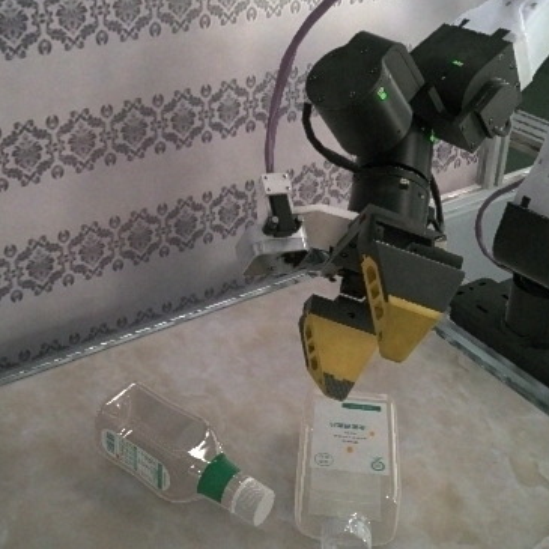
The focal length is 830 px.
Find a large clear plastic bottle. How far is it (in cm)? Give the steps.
Pixel: (334, 471)
Endpoints: (297, 463), (399, 471)
Size in the image = sqrt((399 - 297)**2 + (471 - 463)**2) = 102 px
True size ~ 8.0 cm
Distance from the camera = focal length * true size / size in the image = 830 * 8.0 / 102 = 65.1 cm
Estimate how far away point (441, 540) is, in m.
0.655
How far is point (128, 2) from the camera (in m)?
0.829
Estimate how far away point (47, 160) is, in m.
0.849
